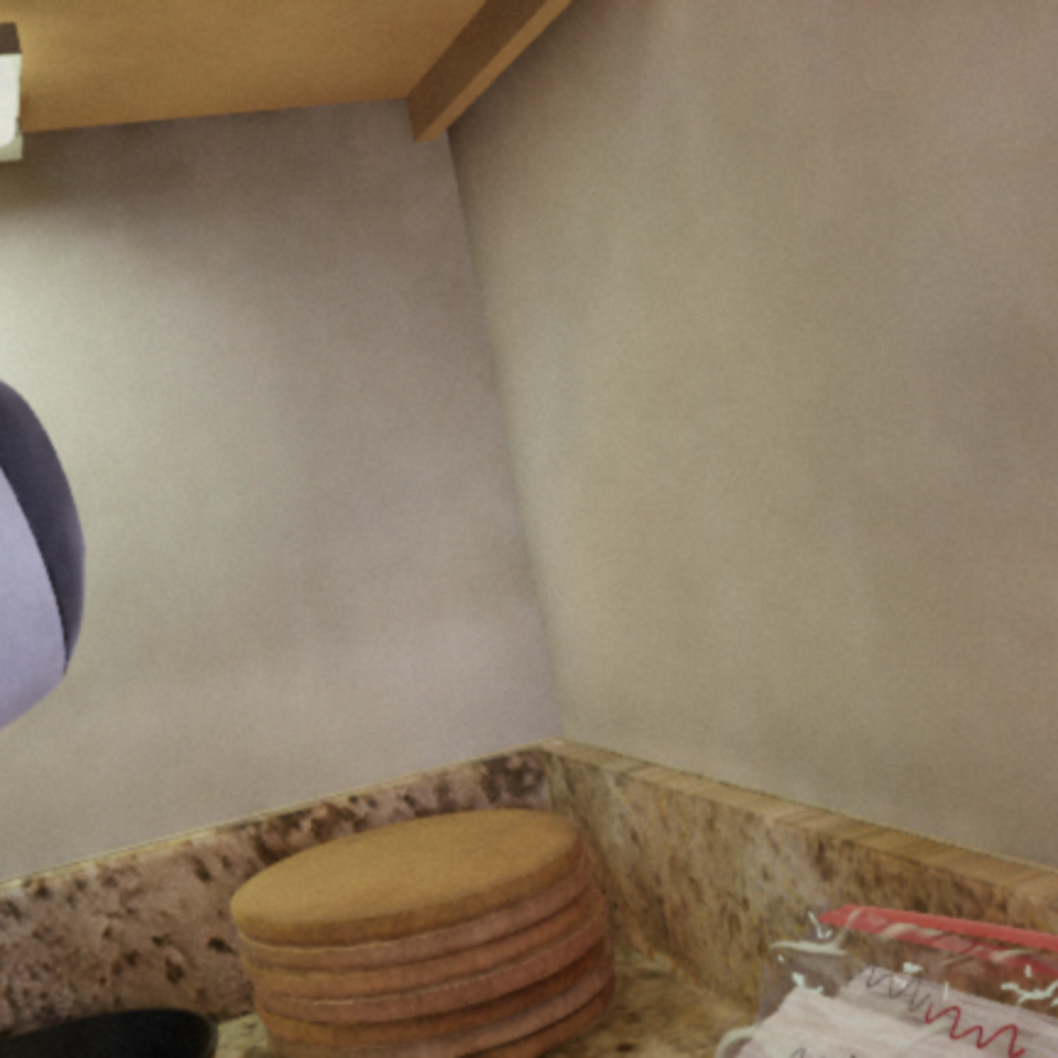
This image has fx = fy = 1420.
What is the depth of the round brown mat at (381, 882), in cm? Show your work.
Actual size ≈ 17.2 cm
Edges: (233, 916), (582, 838)
Size in the image = √((582 - 233)² + (916 - 838)²) = 358 px
Depth = focal length · actual size / size in the image = 1420 · 17.2 / 358 = 68.2 cm
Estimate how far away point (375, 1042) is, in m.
0.637
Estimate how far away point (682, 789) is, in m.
0.675
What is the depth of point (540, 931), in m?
0.655
